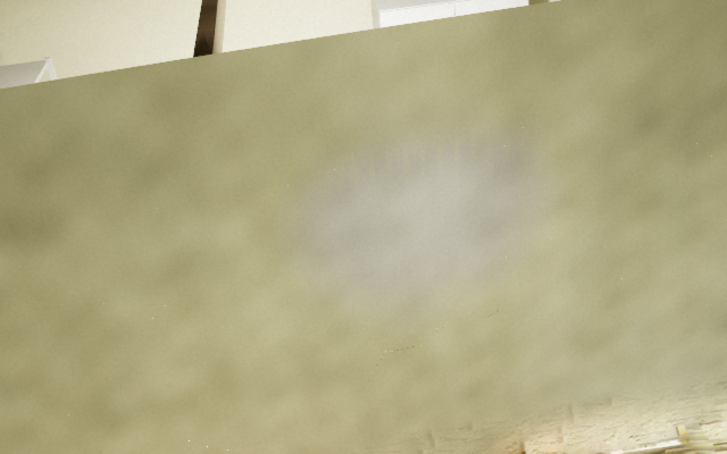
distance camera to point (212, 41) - 213 centimetres
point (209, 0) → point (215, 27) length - 26 centimetres
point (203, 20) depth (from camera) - 228 centimetres
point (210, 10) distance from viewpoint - 235 centimetres
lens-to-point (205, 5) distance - 241 centimetres
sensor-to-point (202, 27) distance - 223 centimetres
